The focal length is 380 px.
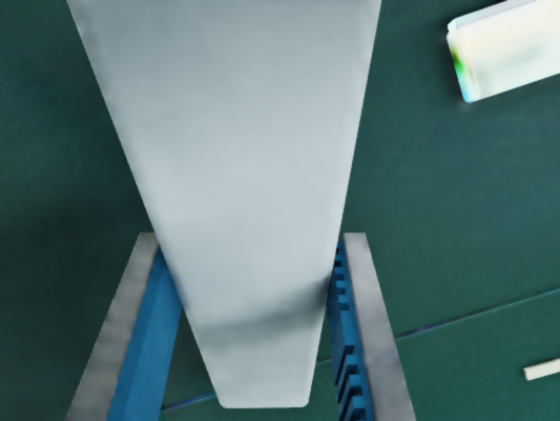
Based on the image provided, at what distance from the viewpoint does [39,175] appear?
0.600 ft

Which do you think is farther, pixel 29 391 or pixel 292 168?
pixel 29 391

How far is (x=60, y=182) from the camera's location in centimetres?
18.3

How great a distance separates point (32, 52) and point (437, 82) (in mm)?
192

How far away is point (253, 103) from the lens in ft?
0.185

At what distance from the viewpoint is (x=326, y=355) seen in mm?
192

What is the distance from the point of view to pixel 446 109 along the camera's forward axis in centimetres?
17.9

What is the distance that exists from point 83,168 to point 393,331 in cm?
17.4

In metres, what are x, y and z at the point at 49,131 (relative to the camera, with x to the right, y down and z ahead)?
(-0.111, -0.038, 0.180)

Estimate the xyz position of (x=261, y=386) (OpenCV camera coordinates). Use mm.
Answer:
(-7, 69, 148)

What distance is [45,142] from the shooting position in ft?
0.594

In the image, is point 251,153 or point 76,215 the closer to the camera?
point 251,153

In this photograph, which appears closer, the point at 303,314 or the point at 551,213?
the point at 303,314

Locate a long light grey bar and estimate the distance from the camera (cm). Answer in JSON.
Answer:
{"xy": [257, 116], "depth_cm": 5.8}

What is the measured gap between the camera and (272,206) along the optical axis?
7.3 centimetres

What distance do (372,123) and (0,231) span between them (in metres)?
0.191

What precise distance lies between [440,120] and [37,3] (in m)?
0.197

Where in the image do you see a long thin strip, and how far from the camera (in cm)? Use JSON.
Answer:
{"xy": [542, 369], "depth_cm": 18.7}

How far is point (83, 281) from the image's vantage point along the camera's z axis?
18.8cm
